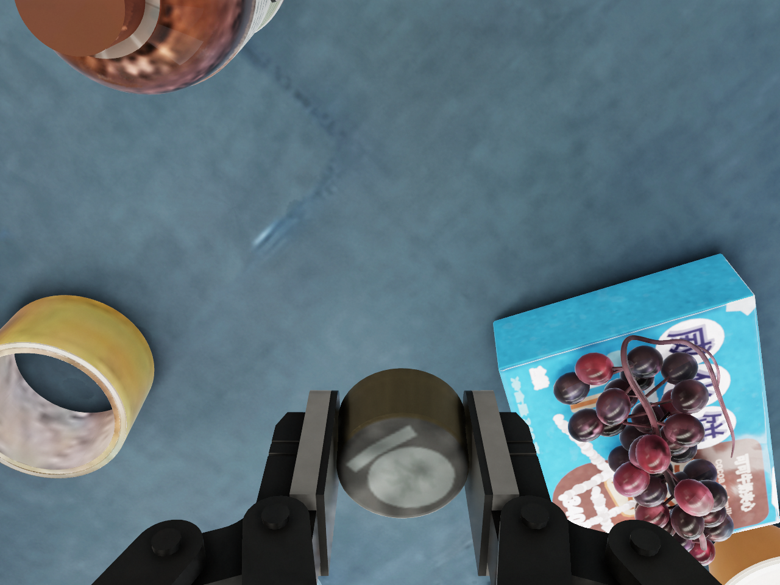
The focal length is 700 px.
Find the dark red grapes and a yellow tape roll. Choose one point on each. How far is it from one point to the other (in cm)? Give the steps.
Dark red grapes: at (709, 517), depth ≈ 39.3 cm
Yellow tape roll: at (83, 345), depth ≈ 37.4 cm
Difference across the image ≈ 35.6 cm
Depth difference = 39.3 − 37.4 = 1.9 cm
Total distance = √(difference across the image² + depth difference²) = √(35.6² + 1.9²) = 35.7 cm
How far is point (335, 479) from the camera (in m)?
0.159
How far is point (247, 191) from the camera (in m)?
0.383
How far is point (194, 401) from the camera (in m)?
0.444
